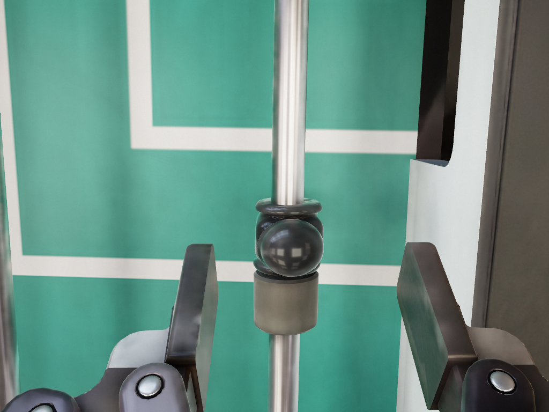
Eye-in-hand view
Between the surface at (534, 322) and the surface at (474, 407), the one that lies farther from the camera is the surface at (534, 322).
Between the surface at (521, 240) and the surface at (265, 96), the distance is 169mm.
The real-world distance between the surface at (474, 407) and the surface at (534, 322) is approximately 130mm.
The distance from the surface at (177, 0) to the surface at (309, 65) is 89mm.
Between the surface at (284, 337) and the surface at (521, 240), the one lying at greater depth is the surface at (284, 337).
